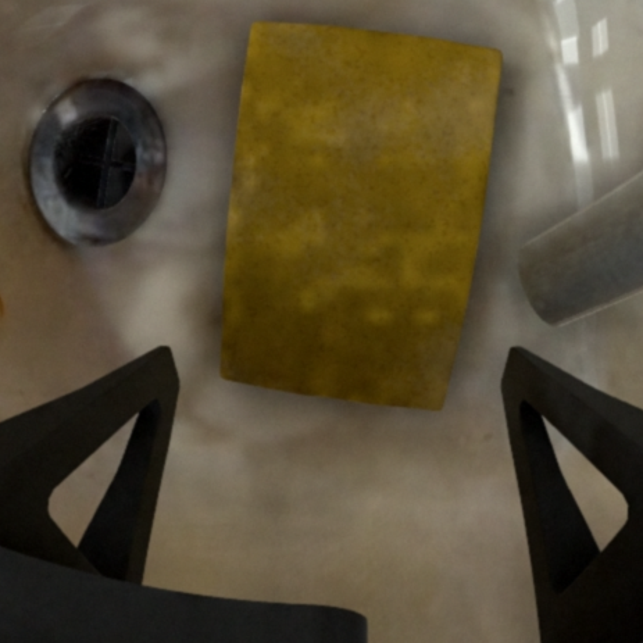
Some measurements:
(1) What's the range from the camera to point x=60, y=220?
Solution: roughly 15.4 centimeters
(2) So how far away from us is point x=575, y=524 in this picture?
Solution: roughly 8.8 centimeters
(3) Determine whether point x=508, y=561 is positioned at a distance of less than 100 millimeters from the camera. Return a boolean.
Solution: false
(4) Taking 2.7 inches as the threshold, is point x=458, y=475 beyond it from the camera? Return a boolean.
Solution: true
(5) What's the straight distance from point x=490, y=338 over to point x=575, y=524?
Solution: roughly 7.7 centimeters
